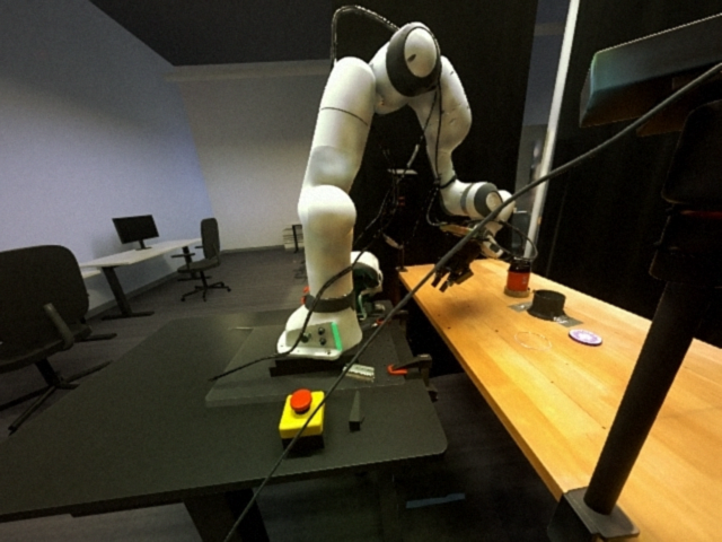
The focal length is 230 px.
Tell me the distance from the viewpoint to the black cup holder at (539, 308). Give it in inches. Roughly is fine.
29 inches
Depth of the spot at pixel (456, 370) minus depth of the spot at pixel (690, 428) in inches? Roughly is fine.
49 inches
Compute the norm of the vector from the black cup holder at (539, 308) to the dark jar at (522, 271). Give it in inches. Roughly is fine.
6 inches
Compare the depth of the dark jar at (522, 271) and the spot at pixel (698, 462); which is closer to the camera?
The spot at pixel (698, 462)
What is the depth value of the spot at pixel (59, 421) in inches? Roughly is fine.
20 inches
What is the distance between the camera and the spot at pixel (197, 388) in inches? Roughly is fine.
23 inches
At what distance from the camera does the spot at pixel (340, 155) appear in inches? Roughly is fine.
18 inches
How distant is the spot at pixel (340, 155) from the spot at pixel (197, 388) in inches? Roughly is fine.
25 inches
